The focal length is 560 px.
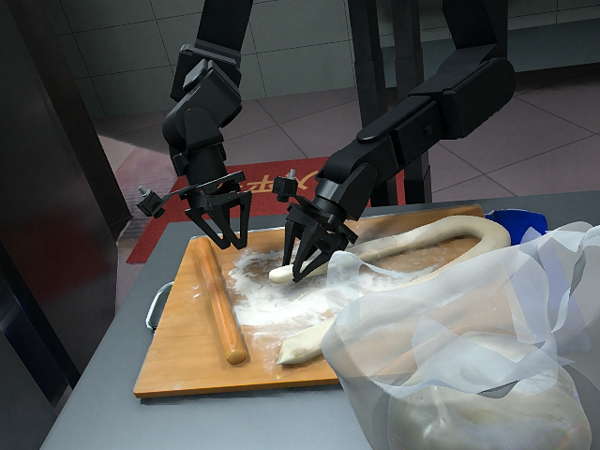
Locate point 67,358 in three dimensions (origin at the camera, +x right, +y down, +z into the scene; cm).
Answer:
(-63.6, 36.6, 152.5)

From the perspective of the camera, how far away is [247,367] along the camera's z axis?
0.700m

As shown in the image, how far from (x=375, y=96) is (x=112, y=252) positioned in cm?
150.9

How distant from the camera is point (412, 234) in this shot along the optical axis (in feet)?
2.746

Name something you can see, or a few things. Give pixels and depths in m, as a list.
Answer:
- wooden rolling pin (223, 323): 0.741 m

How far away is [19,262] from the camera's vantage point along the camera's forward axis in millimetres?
1378

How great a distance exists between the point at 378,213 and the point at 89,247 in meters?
1.403

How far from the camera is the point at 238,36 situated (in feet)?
3.426

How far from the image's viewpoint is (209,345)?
0.747 meters

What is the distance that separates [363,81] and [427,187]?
32.3 centimetres

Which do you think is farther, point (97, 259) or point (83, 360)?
point (97, 259)

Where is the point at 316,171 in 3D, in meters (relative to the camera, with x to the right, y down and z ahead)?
(0.081, -0.267, 2.753)

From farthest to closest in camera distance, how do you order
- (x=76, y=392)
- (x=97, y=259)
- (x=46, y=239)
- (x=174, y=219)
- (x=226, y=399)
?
(x=174, y=219) → (x=97, y=259) → (x=46, y=239) → (x=76, y=392) → (x=226, y=399)

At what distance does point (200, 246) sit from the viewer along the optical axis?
0.906 m

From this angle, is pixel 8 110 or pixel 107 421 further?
pixel 8 110

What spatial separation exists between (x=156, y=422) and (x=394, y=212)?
0.512m

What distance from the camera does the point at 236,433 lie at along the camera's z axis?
64.7cm

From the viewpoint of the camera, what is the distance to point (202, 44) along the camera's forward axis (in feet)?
3.292
